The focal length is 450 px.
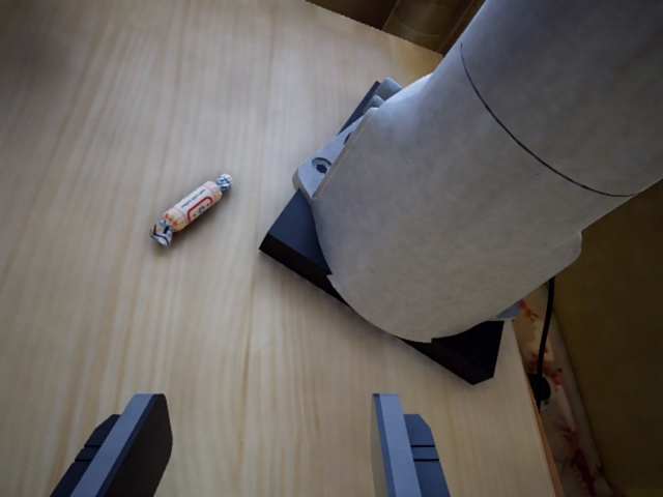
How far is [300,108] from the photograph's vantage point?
375 millimetres

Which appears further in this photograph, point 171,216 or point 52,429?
point 171,216

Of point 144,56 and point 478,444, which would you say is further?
point 144,56

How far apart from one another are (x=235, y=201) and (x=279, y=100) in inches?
4.47

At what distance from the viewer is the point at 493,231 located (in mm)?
209

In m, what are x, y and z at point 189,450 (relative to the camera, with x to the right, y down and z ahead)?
(-0.070, 0.100, 0.220)

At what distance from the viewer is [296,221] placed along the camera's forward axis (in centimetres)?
28.6

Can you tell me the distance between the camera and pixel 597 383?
2.114ft

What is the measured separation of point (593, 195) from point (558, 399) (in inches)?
22.75

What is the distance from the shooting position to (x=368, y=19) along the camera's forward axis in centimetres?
74.3

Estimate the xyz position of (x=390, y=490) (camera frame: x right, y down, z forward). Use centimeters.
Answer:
(1.2, 4.9, 9.0)

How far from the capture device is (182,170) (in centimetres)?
29.9

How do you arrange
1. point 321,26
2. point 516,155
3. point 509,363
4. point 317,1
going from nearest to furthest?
point 516,155 → point 509,363 → point 321,26 → point 317,1

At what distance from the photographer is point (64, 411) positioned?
0.209 m

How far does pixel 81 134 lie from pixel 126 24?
118 mm

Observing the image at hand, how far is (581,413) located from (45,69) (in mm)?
758

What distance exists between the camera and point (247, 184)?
1.031 ft

